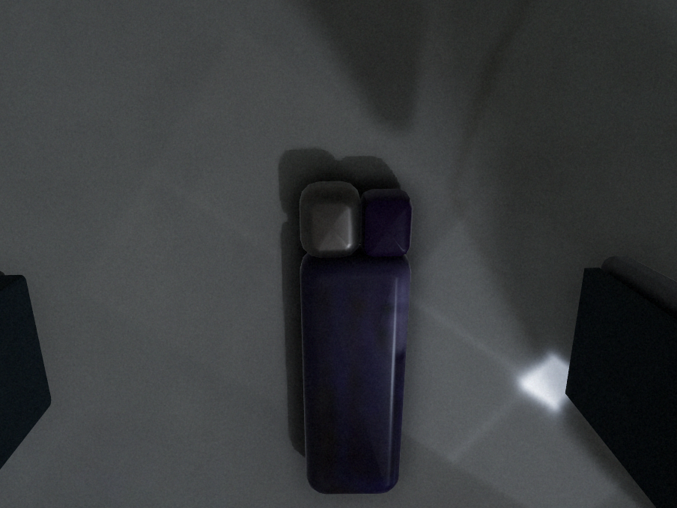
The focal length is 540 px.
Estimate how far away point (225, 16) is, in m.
0.102
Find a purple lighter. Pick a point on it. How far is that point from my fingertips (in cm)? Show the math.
Where the fingertips would meet: pixel (301, 336), depth: about 8.0 cm
Purple lighter: pixel (358, 305), depth: about 11.4 cm
Forward = object depth - fingertip depth = 11.4 - 8.0 = 3.4 cm
Right of the fingertips: about 1.2 cm
Down from the fingertips: about -0.2 cm
Total distance = sqrt(forward^2 + right^2 + down^2) = sqrt(3.4^2 + 1.2^2 + (-0.2)^2) = 3.6 cm
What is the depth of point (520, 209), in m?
0.116
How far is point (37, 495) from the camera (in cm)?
15.1
